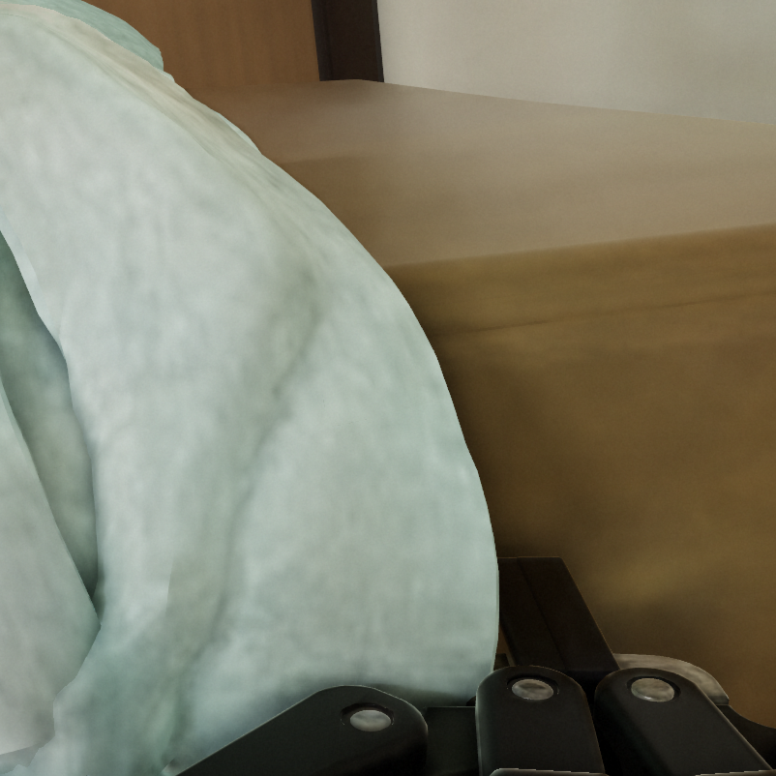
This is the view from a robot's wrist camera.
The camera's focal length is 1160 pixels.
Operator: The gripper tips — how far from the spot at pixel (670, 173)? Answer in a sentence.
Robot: The distance separating the spot at pixel (670, 173) from the fingertips is 11.8 cm.
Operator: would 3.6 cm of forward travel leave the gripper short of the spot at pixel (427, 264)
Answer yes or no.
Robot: no
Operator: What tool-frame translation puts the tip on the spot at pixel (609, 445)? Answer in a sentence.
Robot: My fingers reach the spot at pixel (609, 445) once I move 1.6 cm to the right, 2.2 cm up and 1.5 cm forward.
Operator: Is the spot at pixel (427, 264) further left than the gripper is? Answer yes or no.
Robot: yes
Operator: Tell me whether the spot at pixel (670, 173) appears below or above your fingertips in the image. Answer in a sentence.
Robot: In the image, the spot at pixel (670, 173) is above the fingertips.
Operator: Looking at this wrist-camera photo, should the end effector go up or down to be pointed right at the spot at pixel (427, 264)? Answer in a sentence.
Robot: To face the spot at pixel (427, 264) head-on, the arm should shift in its camera frame up.
